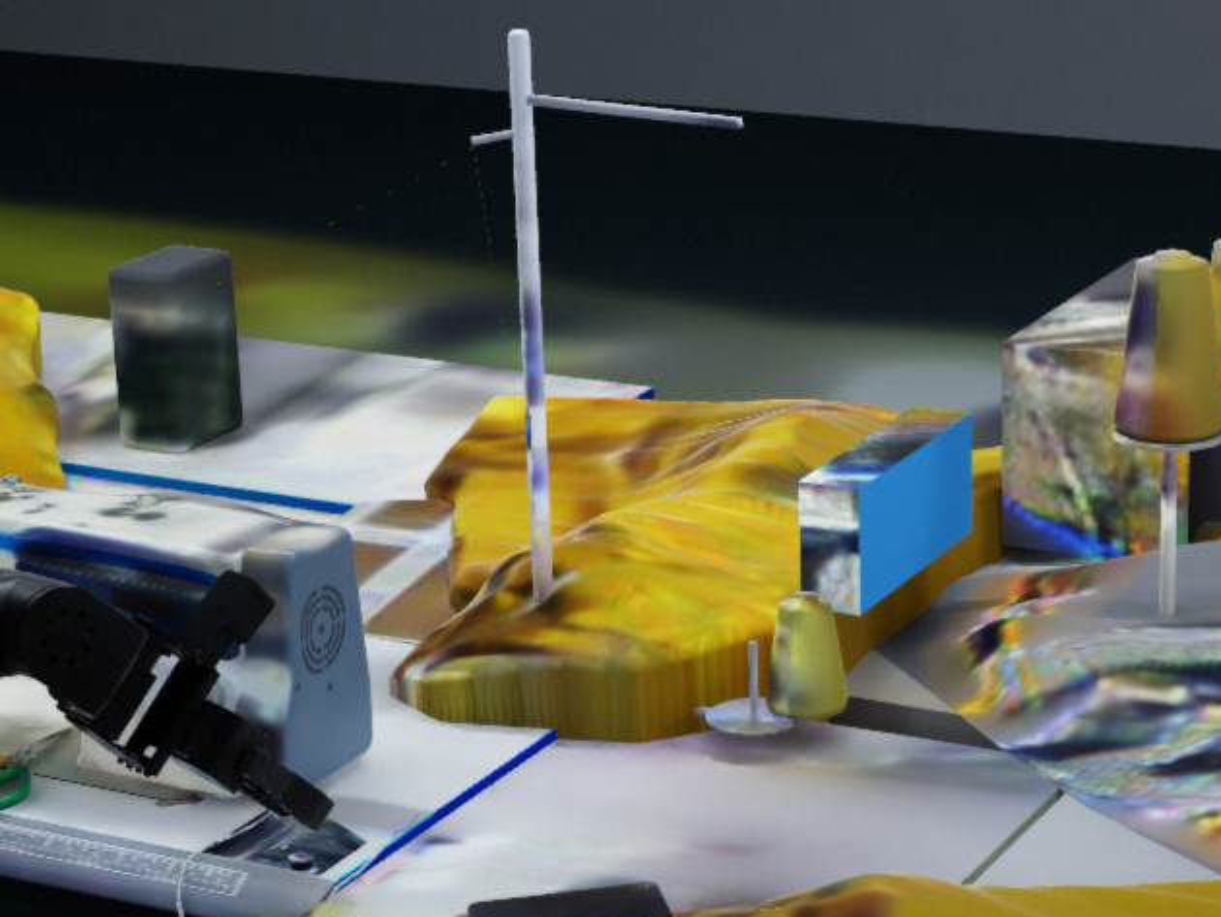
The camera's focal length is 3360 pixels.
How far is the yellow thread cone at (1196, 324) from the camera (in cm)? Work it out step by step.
Real size ≈ 16.9 cm
Endpoints: (1190, 254), (1207, 440)
Size in the image = √((1207 - 1190)² + (440 - 254)²) = 187 px
Depth = focal length · real size / size in the image = 3360 · 16.9 / 187 = 303.7 cm
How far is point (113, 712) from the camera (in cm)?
260.7
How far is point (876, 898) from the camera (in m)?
2.574
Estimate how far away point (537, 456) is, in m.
3.065
